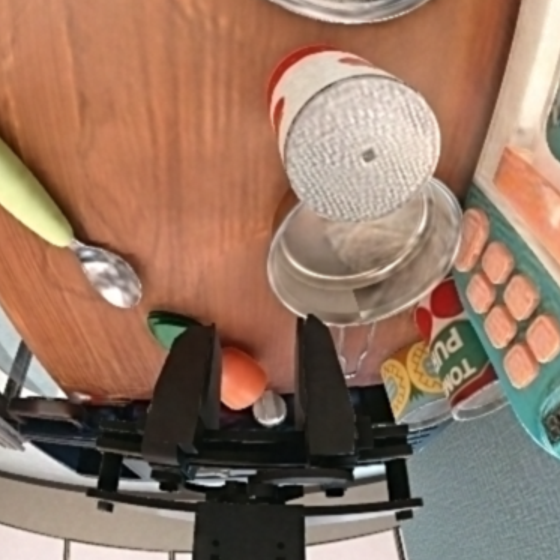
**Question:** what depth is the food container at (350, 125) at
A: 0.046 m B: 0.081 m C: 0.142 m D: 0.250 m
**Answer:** B

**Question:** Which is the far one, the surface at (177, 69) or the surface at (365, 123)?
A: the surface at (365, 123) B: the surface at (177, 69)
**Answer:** B

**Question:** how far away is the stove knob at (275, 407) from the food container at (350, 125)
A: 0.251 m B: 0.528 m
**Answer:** A

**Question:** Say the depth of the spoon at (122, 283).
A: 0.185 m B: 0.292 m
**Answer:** A

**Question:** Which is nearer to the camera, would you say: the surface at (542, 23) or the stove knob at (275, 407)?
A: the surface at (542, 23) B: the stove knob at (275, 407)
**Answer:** A

